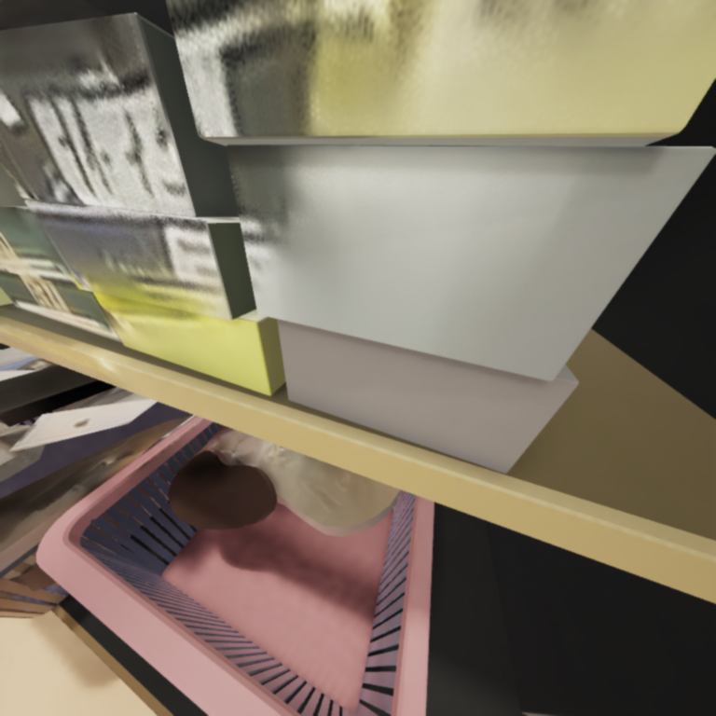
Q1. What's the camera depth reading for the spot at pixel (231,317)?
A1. About 6.3 centimetres

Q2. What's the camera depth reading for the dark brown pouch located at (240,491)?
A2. About 21.1 centimetres

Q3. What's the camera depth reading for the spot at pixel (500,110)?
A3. About 2.6 centimetres

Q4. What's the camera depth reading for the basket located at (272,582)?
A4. About 25.3 centimetres

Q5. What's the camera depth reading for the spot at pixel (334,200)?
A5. About 3.9 centimetres

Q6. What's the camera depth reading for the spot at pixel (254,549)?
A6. About 27.6 centimetres

